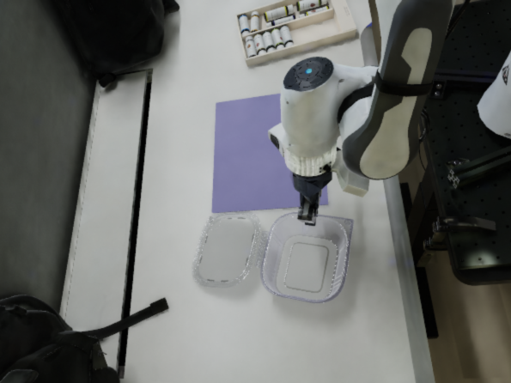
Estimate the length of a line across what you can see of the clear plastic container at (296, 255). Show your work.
True span ≈ 17.9 cm
Edge pixels: (257, 250), (348, 263)
Span in the image = √((348 − 257)² + (263 − 250)²) = 92 px
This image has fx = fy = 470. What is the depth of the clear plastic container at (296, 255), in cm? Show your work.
Depth = focal length × true span ÷ span in the image = 470 × 17.9 ÷ 92 = 91.4 cm
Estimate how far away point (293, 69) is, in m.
0.69
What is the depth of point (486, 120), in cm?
92.4
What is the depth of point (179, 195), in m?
1.12
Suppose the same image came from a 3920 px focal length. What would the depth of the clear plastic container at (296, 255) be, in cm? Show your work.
Depth = focal length × true span ÷ span in the image = 3920 × 17.9 ÷ 92 = 762.7 cm
